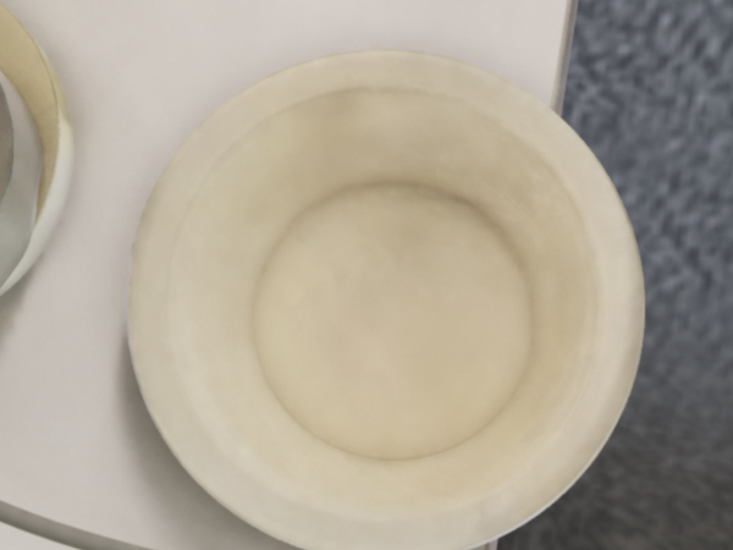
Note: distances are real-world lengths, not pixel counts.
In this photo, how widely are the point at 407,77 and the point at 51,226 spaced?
0.13 m

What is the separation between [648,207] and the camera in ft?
5.84

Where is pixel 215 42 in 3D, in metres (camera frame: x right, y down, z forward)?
(-0.049, -0.076, 1.057)

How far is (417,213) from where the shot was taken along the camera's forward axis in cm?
104.0

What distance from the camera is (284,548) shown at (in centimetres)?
102.7

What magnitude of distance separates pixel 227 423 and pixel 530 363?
0.10 metres

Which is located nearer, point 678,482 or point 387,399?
point 387,399

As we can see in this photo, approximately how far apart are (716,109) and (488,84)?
79.6 centimetres

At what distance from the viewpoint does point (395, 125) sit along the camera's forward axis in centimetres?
102.5

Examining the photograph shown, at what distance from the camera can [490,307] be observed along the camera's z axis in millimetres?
1033

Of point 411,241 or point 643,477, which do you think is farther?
point 643,477

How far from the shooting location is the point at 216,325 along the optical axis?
1.03m

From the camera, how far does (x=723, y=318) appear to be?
1.77 metres

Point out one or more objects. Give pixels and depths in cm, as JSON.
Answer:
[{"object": "cream bowl", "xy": [445, 241], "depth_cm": 103.8}]

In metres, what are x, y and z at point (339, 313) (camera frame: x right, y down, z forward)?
(-0.009, 0.012, 1.037)

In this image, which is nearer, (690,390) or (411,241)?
(411,241)

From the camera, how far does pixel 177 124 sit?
1.05 metres

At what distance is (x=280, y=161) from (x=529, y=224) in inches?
3.20
